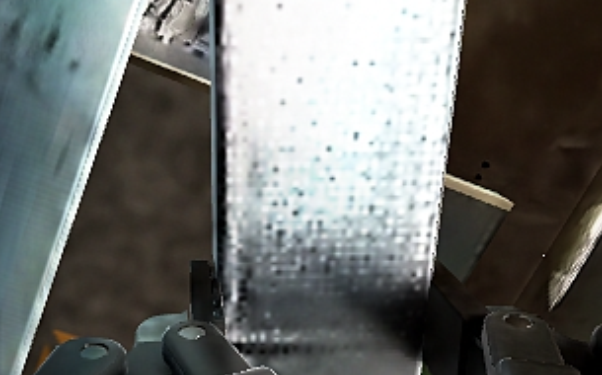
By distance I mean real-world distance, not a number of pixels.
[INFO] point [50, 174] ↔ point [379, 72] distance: 0.117 m
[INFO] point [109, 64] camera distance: 0.196 m
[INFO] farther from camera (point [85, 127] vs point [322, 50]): point [85, 127]
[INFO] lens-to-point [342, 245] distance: 0.149 m
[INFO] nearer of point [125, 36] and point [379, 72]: point [379, 72]
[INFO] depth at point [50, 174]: 0.201 m
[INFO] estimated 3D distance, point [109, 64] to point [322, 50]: 0.088 m
